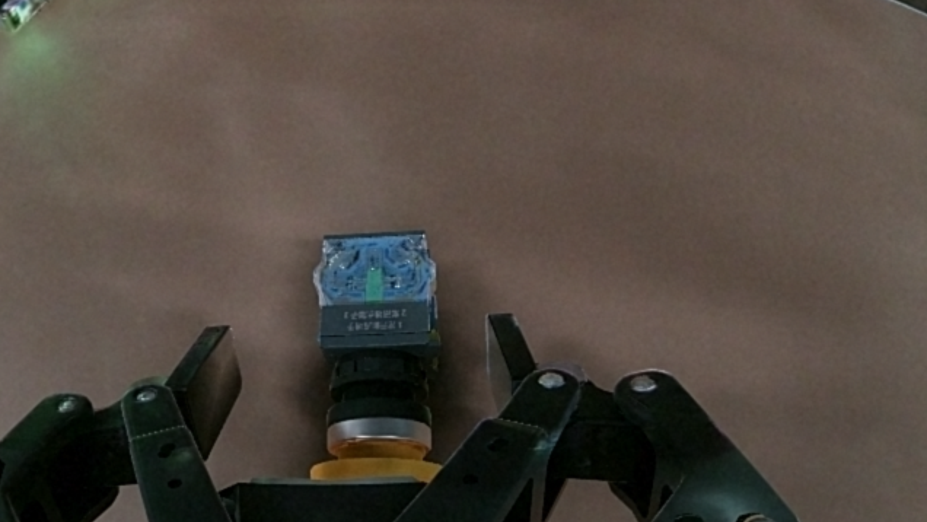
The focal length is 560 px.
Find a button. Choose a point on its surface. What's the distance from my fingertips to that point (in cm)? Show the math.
Where the fingertips would meet: at (365, 344), depth ≈ 16.1 cm
Button: at (384, 376), depth ≈ 14.5 cm
Forward = object depth − fingertip depth = 14.5 − 16.1 = -1.6 cm
Right of the fingertips ≈ 0.6 cm
Down from the fingertips ≈ 0.4 cm
Distance = √(forward² + right² + down²) = √((-1.6)² + 0.6² + 0.4²) = 1.8 cm
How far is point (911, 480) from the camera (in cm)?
12.1
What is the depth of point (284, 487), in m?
0.084
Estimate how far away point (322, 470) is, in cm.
13.0
